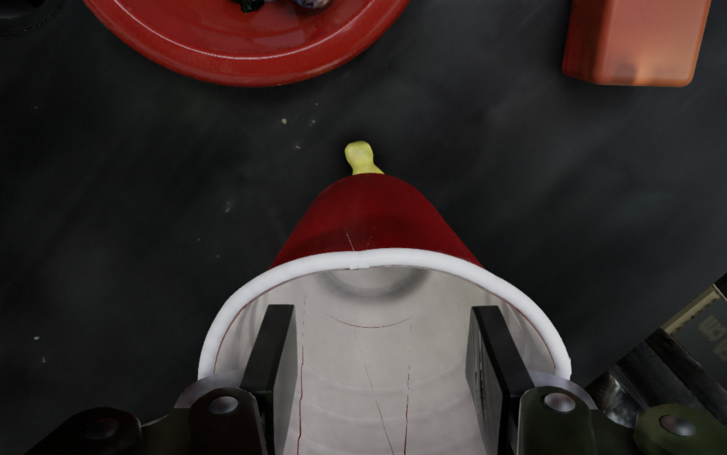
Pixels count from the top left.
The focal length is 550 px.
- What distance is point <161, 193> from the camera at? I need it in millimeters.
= 321
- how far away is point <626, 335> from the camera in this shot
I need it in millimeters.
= 357
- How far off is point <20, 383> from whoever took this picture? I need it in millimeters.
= 363
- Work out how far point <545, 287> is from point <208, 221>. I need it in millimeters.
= 211
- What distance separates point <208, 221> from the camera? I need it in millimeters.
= 327
